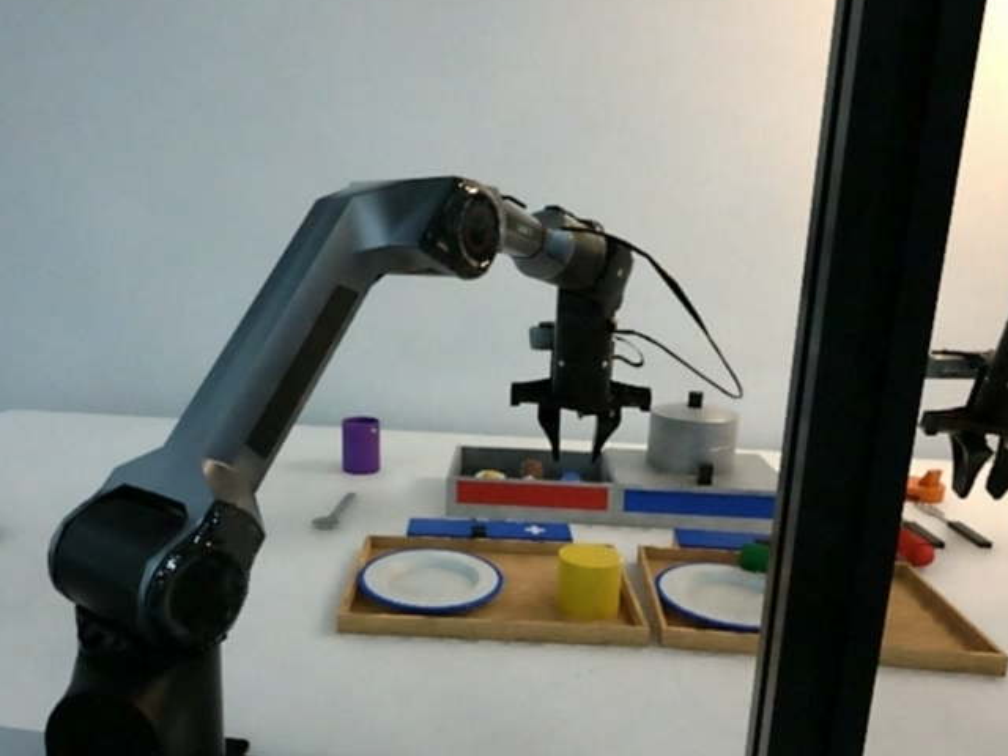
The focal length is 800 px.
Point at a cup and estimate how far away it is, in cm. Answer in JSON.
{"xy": [583, 578], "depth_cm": 62.5}
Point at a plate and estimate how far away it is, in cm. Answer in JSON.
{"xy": [391, 585], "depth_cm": 68.6}
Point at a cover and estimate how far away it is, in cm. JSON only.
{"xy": [703, 418], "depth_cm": 84.9}
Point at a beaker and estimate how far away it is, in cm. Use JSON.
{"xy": [358, 452], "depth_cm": 100.5}
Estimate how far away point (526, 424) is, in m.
1.21
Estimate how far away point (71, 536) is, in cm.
41.0
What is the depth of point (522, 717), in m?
0.51
